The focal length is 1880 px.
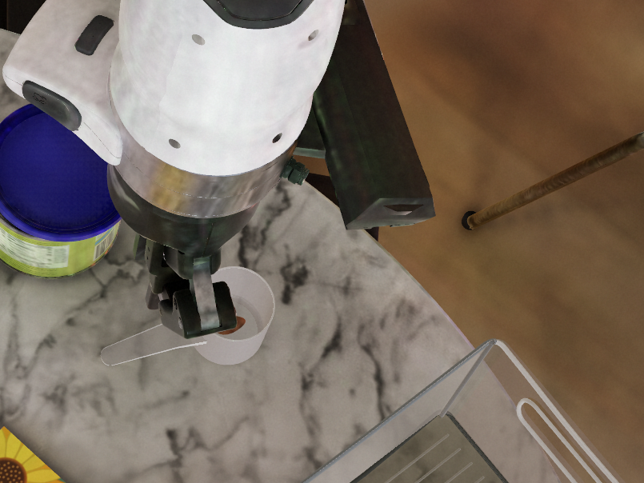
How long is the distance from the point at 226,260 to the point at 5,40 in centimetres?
19.5

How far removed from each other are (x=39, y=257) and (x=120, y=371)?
8.1cm

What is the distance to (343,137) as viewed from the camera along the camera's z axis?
85.6 centimetres

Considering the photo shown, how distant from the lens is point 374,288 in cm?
113.0

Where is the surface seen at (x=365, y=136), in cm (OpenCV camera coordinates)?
(2.0, -4.8, 85.6)

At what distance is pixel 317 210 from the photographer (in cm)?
114.3

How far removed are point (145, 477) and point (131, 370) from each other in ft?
0.210

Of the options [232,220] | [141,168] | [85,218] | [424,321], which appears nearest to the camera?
[141,168]

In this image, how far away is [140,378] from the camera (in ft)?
3.562

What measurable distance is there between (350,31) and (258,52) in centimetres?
18.8

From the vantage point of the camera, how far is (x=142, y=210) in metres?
0.857

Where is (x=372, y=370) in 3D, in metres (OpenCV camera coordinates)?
(0.030, 0.076, 1.110)

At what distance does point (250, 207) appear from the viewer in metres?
0.868

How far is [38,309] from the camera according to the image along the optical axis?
1092 mm

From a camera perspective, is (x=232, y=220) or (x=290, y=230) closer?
(x=232, y=220)

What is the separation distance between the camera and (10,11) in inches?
58.44

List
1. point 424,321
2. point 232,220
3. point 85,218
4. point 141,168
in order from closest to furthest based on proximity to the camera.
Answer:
1. point 141,168
2. point 232,220
3. point 85,218
4. point 424,321

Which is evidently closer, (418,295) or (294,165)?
(294,165)

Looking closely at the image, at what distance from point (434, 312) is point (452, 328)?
0.047 feet

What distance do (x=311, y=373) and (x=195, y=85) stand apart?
40.8cm

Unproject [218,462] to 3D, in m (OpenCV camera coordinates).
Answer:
(-0.059, 0.127, 1.074)

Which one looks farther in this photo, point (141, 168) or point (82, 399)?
point (82, 399)

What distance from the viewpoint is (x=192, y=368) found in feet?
3.586
